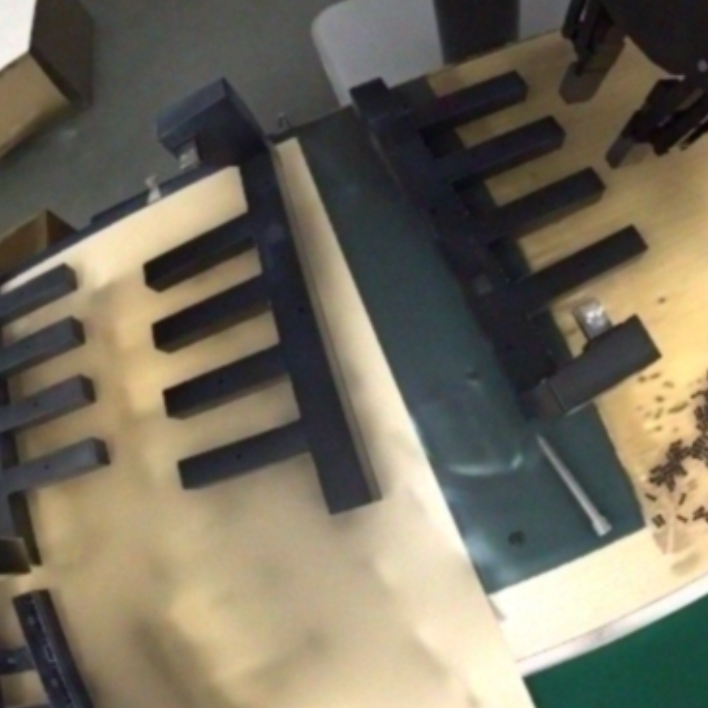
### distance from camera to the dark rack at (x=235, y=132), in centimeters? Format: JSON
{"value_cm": 29.2}

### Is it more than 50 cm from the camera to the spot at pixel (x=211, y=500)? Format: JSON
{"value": false}

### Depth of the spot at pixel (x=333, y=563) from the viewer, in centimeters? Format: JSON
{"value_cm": 27.2}

